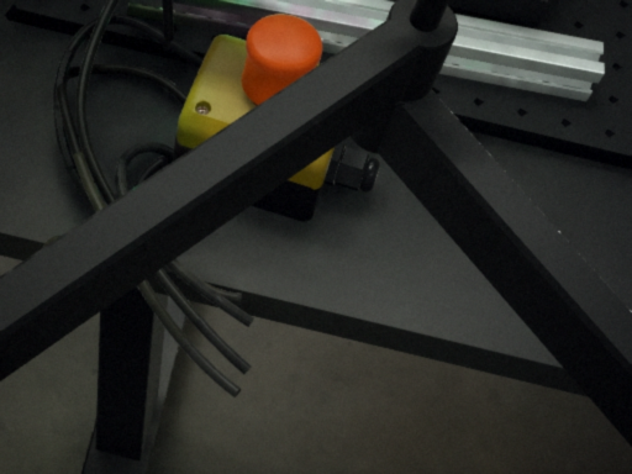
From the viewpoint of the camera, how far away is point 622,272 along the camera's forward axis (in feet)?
2.718

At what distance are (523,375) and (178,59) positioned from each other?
26.5cm

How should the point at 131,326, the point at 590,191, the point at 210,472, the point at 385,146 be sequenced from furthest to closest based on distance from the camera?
the point at 210,472
the point at 131,326
the point at 590,191
the point at 385,146

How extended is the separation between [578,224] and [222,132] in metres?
0.426

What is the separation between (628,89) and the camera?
0.885 metres

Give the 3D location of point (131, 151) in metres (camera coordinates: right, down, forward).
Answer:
(-0.099, -0.046, 0.812)

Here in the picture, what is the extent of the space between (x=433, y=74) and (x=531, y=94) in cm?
38.5

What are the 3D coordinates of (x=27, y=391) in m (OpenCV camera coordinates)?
(-0.322, 0.173, 1.697)

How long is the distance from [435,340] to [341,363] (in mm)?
984

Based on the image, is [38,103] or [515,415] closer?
[38,103]

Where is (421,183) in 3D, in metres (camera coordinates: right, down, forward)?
(0.036, -0.018, 0.514)

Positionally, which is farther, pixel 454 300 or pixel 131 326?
pixel 131 326

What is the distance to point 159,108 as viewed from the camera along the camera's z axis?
848mm

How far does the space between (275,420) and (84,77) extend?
970 millimetres

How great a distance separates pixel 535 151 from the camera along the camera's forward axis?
867 millimetres

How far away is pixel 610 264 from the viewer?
83.0cm

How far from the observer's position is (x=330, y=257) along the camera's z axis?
2.652ft

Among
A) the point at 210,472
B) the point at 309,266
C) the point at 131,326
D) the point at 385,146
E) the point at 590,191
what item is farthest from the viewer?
the point at 210,472

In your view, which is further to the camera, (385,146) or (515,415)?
(515,415)

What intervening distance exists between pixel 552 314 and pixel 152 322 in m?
0.905

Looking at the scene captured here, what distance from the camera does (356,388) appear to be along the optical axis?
175.5cm

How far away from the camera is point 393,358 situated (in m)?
1.783

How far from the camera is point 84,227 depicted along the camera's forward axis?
429 millimetres
